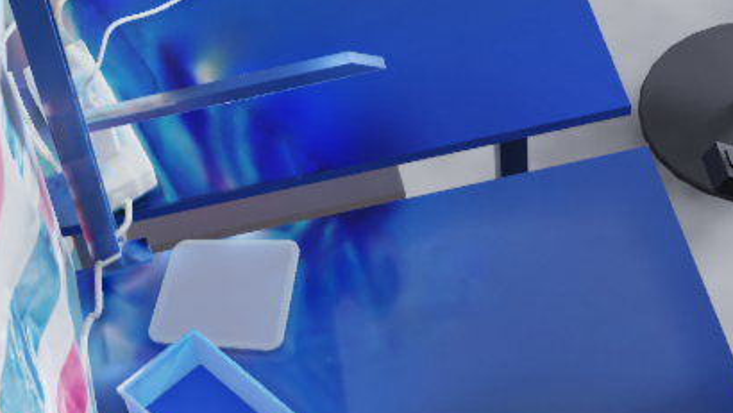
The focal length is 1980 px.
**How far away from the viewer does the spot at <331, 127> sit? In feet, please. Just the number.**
6.9

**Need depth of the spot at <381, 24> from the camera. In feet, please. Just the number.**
7.2

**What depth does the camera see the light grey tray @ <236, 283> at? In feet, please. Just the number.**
6.5

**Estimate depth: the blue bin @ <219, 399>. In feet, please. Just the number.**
6.2

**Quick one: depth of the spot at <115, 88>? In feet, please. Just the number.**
7.1

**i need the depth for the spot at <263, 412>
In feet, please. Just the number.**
6.1

